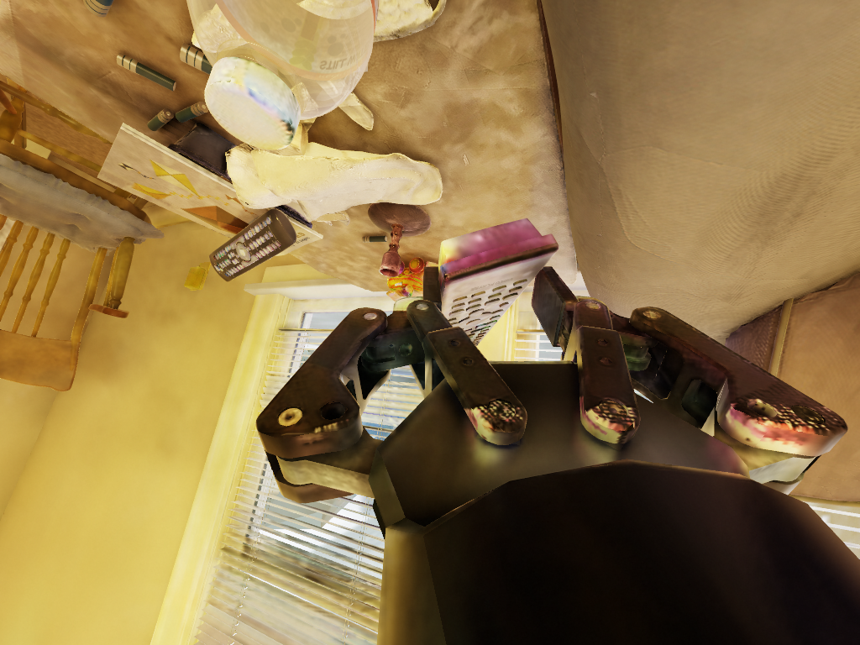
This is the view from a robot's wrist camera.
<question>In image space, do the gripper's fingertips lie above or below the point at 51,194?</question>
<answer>below</answer>
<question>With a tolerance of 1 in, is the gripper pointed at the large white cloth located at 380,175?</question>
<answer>no</answer>
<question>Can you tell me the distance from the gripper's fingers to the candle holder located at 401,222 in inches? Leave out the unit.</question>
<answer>14</answer>
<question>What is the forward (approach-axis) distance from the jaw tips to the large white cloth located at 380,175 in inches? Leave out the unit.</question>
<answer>10</answer>
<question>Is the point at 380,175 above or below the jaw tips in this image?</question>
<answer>above</answer>
